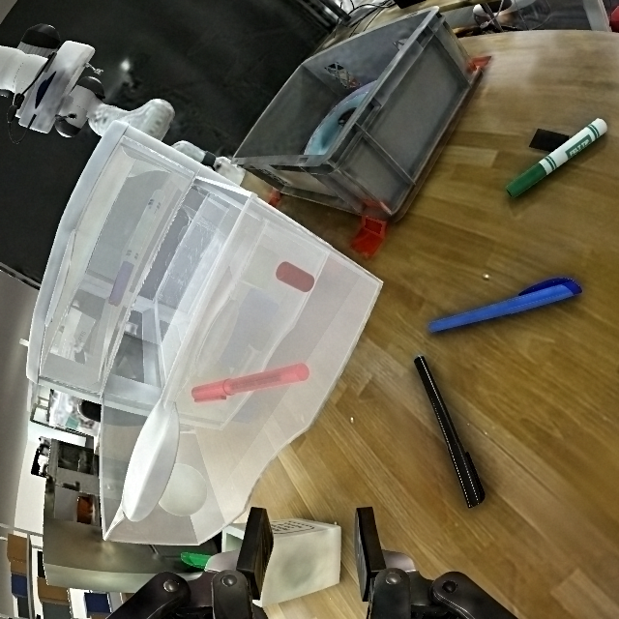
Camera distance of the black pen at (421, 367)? 25.1 centimeters or so.
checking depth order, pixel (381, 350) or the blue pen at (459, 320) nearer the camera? The blue pen at (459, 320), I think.
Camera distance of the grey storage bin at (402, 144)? 30.7 centimeters from the camera.
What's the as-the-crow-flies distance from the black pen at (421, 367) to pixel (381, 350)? Roughly 5.7 centimeters.
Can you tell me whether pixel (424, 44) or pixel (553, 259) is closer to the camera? That's pixel (553, 259).
